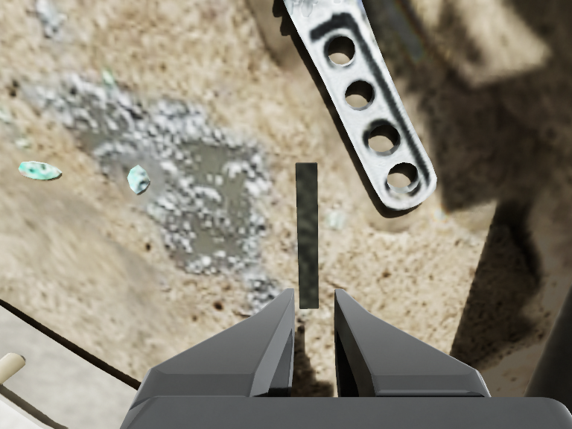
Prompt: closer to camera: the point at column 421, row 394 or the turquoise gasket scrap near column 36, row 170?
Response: point at column 421, row 394

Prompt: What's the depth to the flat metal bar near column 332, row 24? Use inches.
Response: 7.3

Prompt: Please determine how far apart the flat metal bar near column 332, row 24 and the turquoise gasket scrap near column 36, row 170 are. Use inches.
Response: 6.2

